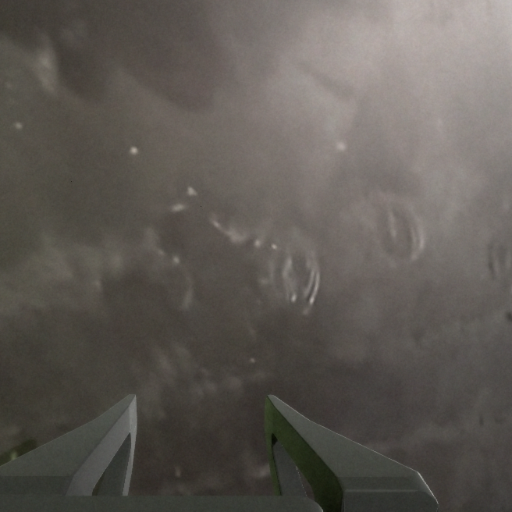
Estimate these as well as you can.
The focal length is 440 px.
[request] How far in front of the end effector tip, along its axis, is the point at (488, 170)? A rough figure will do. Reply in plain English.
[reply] Estimated 5 inches.
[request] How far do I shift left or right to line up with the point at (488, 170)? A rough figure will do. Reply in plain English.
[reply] Looks like 7 inches to the right.
